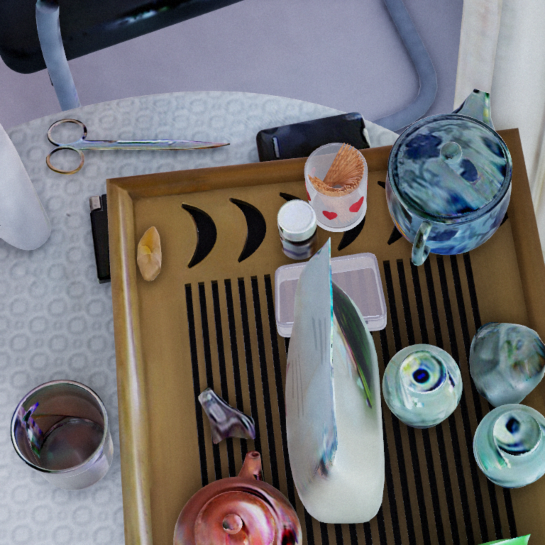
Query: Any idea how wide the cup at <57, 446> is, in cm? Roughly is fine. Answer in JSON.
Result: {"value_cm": 7}
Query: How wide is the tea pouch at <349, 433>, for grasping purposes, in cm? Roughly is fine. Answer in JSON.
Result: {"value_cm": 6}
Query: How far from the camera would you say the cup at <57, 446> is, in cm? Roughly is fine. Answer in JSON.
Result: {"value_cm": 118}
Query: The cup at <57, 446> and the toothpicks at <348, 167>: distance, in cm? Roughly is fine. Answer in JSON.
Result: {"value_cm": 31}
